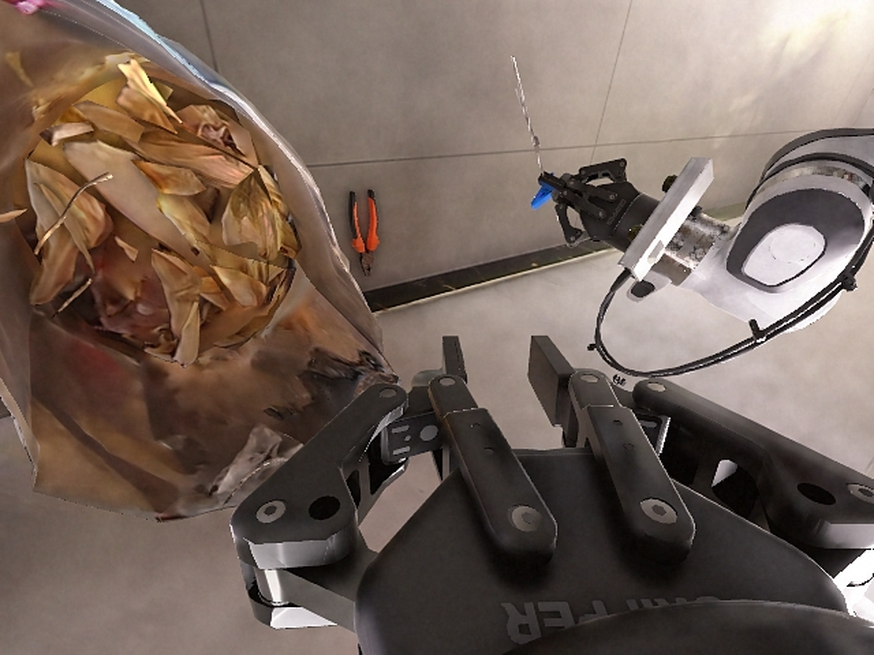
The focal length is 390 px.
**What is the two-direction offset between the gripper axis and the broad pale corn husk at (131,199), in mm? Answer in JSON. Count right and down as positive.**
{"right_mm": -326, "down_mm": -47}

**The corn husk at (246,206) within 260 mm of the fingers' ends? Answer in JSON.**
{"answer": false}

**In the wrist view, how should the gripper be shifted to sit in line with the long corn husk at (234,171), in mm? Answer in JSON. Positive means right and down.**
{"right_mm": -238, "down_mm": -74}

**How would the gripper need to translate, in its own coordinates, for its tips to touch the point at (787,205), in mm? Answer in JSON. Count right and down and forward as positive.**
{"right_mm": 308, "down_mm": -45, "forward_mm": 219}

